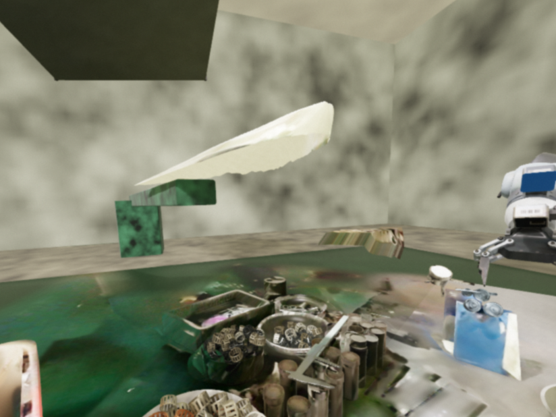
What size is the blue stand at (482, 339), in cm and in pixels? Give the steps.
Real size ≈ 20.9 cm
Edges: (482, 288), (482, 368)
Size in the image = 368 − 288 = 80 px
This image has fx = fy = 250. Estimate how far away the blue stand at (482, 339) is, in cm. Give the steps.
Distance = focal length × real size / size in the image = 250 × 20.9 / 80 = 65.3 cm
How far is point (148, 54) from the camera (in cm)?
78.5
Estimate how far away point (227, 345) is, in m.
0.641
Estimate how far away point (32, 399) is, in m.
0.183
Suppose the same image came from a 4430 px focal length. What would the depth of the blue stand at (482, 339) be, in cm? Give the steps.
Distance = focal length × real size / size in the image = 4430 × 20.9 / 80 = 1157.3 cm
